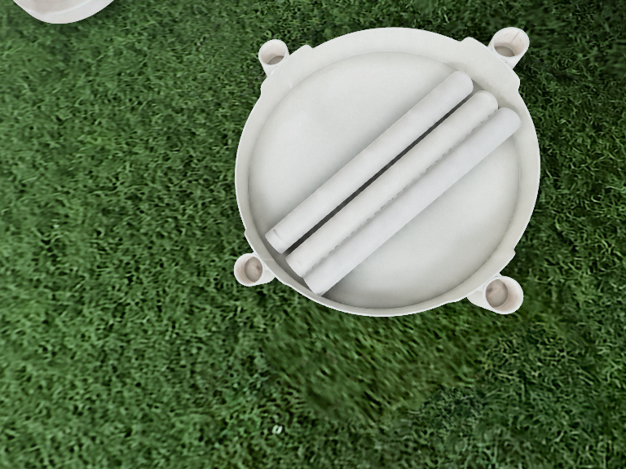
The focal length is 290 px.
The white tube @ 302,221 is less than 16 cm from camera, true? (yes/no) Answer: no
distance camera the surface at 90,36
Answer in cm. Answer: around 44.9 cm
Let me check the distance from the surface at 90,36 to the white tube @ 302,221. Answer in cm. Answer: around 45.9 cm
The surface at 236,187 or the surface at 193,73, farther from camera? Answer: the surface at 193,73
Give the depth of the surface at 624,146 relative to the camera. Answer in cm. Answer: around 30.6 cm
